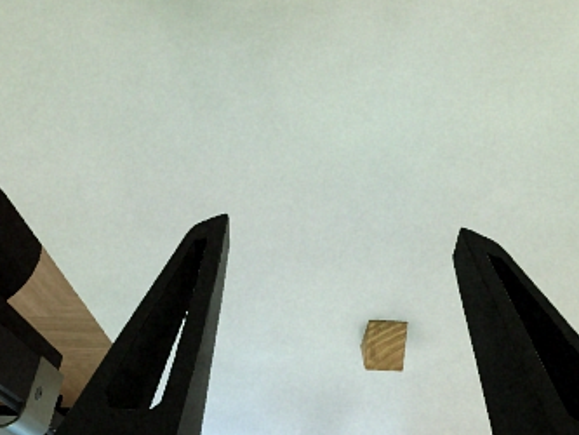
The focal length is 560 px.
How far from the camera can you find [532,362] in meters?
0.087

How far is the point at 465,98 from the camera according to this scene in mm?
189

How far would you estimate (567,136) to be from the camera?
0.661 ft

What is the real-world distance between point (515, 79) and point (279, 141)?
8.6 centimetres

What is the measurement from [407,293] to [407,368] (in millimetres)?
132

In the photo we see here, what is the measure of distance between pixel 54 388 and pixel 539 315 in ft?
1.592

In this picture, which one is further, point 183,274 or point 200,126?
point 200,126

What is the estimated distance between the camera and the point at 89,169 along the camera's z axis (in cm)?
23.4

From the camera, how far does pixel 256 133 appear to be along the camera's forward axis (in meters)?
0.209

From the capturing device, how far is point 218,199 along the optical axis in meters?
0.247

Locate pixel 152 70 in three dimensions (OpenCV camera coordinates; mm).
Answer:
(-45, -48, 186)

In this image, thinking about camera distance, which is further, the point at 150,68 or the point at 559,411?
the point at 150,68

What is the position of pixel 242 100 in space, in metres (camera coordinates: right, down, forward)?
(-0.016, -0.041, 0.195)

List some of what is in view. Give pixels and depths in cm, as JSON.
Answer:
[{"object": "wooden building block", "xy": [388, 354], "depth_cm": 35.3}]

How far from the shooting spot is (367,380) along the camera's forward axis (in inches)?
17.91

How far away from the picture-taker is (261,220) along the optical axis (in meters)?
0.260

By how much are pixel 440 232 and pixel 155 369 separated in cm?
18.7

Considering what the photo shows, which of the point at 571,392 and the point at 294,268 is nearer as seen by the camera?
the point at 571,392
